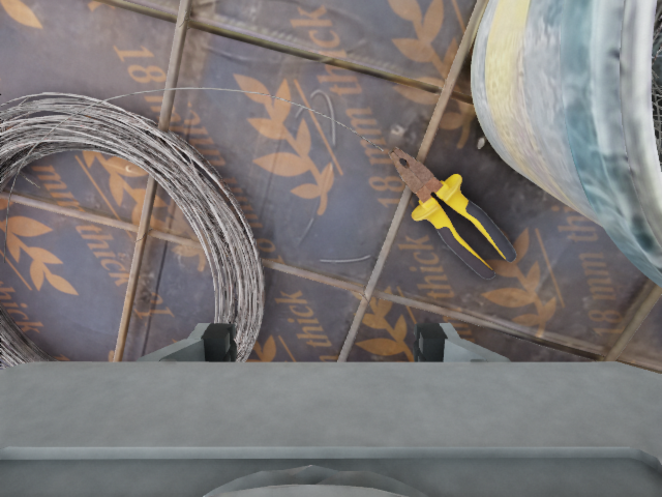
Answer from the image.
Is the gripper more to the left than the surface at (x=160, y=141) is? No
Check the wrist cam and decide if the hand goes up or down to aim at the surface at (x=160, y=141). Up in the wrist-cam view.
Which one is the hand closer to, the surface at (x=189, y=149) or the surface at (x=597, y=192)? the surface at (x=597, y=192)
How far to the left or right of where the gripper is pointing is the wire coil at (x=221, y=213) in m? No need to be exact. Roughly 0.12 m to the left for the wire coil.
